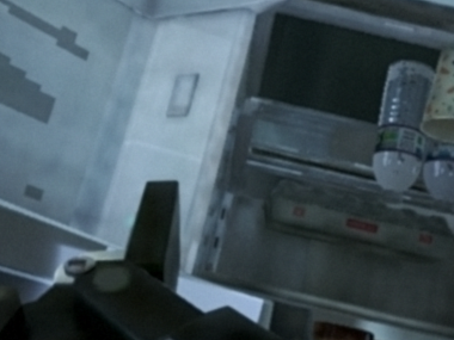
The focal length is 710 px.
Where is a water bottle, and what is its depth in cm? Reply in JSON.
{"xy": [397, 165], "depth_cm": 92.0}
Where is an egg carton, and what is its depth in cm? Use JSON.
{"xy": [381, 223], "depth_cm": 103.1}
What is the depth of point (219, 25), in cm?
50.7
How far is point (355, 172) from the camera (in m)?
1.000
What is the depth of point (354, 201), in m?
1.046
